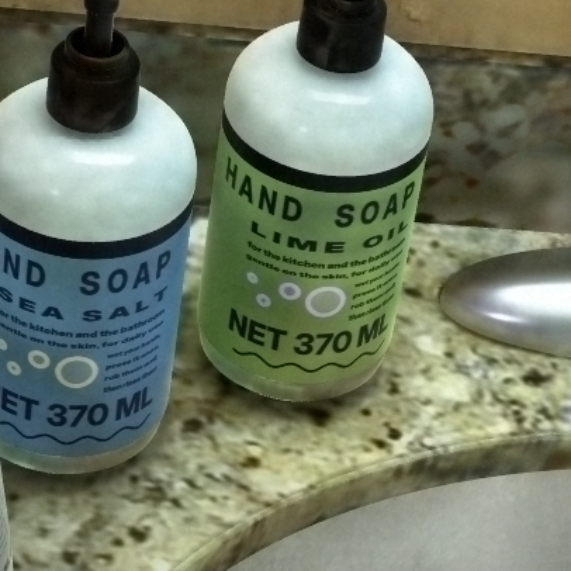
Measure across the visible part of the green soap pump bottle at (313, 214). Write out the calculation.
True size ≈ 6.6 cm
Endpoints: (210, 198), (411, 230)
Apparent size = √((411 − 210)² + (230 − 198)²) = 204 px
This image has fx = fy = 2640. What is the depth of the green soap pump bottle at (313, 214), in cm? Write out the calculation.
Depth = focal length × true size / apparent size = 2640 × 6.6 / 204 = 85.4 cm
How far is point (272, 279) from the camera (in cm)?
85.3
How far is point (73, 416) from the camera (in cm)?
82.4
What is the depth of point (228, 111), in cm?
83.9
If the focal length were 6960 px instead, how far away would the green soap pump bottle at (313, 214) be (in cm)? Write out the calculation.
Depth = focal length × true size / apparent size = 6960 × 6.6 / 204 = 225.2 cm
